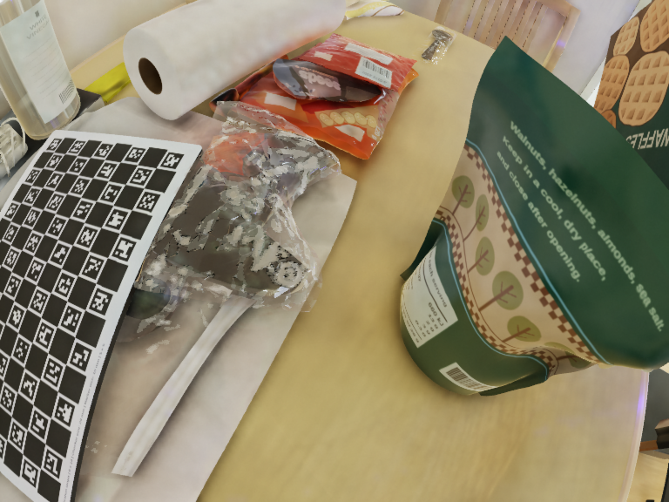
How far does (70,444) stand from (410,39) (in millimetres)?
654

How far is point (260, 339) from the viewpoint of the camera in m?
0.226

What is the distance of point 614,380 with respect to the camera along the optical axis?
9.46 inches

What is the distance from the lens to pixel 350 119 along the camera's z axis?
311mm

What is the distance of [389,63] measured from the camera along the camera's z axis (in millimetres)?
340

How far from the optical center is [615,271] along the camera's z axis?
0.095m

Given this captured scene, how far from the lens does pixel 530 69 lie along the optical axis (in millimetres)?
99

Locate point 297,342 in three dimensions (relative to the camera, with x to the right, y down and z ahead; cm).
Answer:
(-2.6, 6.4, 23.1)

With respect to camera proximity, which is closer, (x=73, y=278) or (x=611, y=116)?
(x=73, y=278)

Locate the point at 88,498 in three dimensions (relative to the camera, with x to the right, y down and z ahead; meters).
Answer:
(-0.173, 0.174, 0.147)

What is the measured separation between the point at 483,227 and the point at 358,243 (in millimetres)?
134

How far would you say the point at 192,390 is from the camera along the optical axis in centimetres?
20.2

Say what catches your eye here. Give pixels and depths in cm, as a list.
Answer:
- wooden chair (566, 12): 77.0 cm
- green snack bag (536, 289): 12.3 cm
- clear plastic bag (222, 249): 20.6 cm
- flat red packet (380, 63): 33.1 cm

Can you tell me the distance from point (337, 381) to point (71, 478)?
0.646 ft

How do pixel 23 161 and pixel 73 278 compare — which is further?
pixel 23 161

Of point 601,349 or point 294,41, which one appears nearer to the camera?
point 601,349

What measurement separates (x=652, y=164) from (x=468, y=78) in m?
0.347

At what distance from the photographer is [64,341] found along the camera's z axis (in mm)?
172
